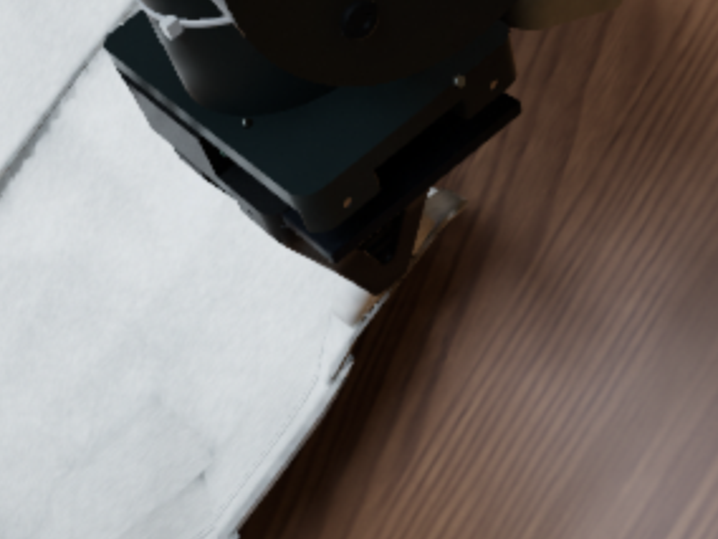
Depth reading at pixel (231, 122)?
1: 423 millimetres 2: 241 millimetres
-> 2
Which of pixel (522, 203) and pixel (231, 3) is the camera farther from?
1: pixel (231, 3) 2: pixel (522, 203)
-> 2
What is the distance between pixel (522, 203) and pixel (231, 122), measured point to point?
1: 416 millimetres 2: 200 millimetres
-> 2
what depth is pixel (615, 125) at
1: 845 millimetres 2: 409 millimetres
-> 2
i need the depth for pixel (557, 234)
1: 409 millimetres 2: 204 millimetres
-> 1
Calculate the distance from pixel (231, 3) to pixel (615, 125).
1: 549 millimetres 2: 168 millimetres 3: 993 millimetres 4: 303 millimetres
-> 4
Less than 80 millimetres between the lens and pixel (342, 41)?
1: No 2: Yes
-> 1
